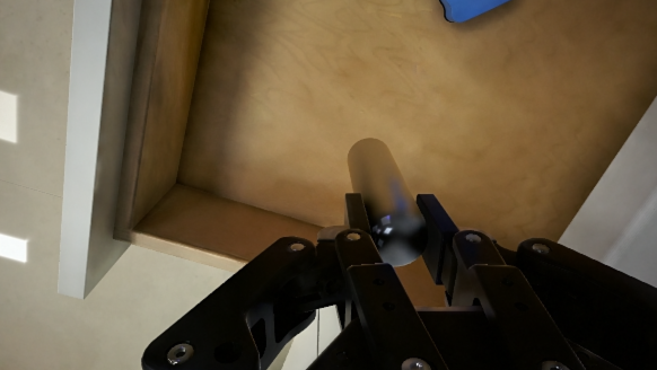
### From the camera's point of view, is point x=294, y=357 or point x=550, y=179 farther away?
Point x=294, y=357

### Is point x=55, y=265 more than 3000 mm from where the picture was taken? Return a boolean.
False

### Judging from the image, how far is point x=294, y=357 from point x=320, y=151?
965 mm

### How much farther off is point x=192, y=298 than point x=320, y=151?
948 mm

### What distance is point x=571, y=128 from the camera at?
341 mm

